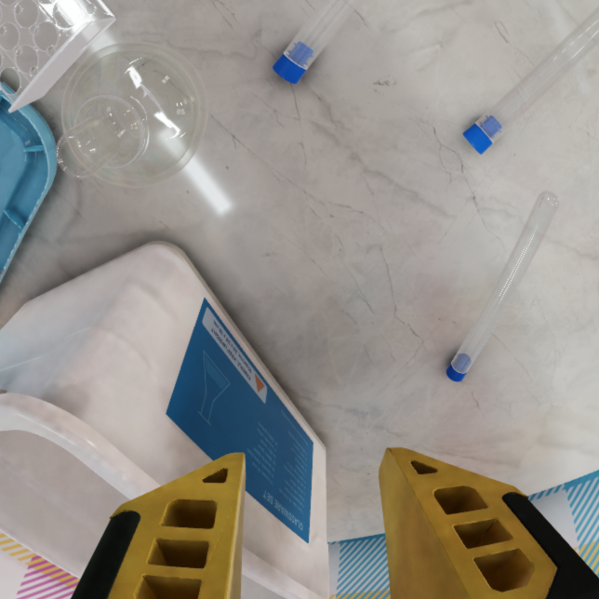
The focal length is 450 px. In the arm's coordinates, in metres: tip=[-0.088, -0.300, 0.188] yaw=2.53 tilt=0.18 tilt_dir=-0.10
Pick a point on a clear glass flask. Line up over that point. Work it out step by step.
Clear glass flask: at (110, 126)
Going straight down, the gripper lands at: (332, 180)
Gap right in the picture ≈ -0.096 m
Gap up in the picture ≈ 0.053 m
Picture right, in the arm's axes = (cos(yaw), sin(yaw)) = (cos(2.53), sin(2.53)) = (-0.819, 0.574)
Picture up, in the arm's axes = (-sin(yaw), cos(yaw)) = (-0.574, -0.819)
Move = gap right × picture right + gap up × picture up = -0.096 × (-0.819, 0.574) + 0.053 × (-0.574, -0.819) = (0.048, -0.099) m
Target = tip + move = (-0.088, -0.300) + (0.048, -0.099) = (-0.040, -0.399) m
Distance to move = √(0.048² + (-0.099)²) = 0.110 m
Lined up before the move (within 0.02 m)? 0.110 ≥ 0.02, so no
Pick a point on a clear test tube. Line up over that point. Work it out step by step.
Clear test tube: at (525, 246)
Going straight down, the gripper lands at: (332, 180)
Gap right in the picture ≈ 0.126 m
Gap up in the picture ≈ -0.024 m
Picture right, in the arm's axes = (cos(yaw), sin(yaw)) = (cos(2.53), sin(2.53)) = (-0.819, 0.574)
Picture up, in the arm's axes = (-sin(yaw), cos(yaw)) = (-0.574, -0.819)
Move = gap right × picture right + gap up × picture up = 0.126 × (-0.819, 0.574) + (-0.024) × (-0.574, -0.819) = (-0.089, 0.092) m
Target = tip + move = (-0.088, -0.300) + (-0.089, 0.092) = (-0.177, -0.208) m
Distance to move = √((-0.089)² + 0.092²) = 0.128 m
Lined up before the move (within 0.02 m)? 0.128 ≥ 0.02, so no
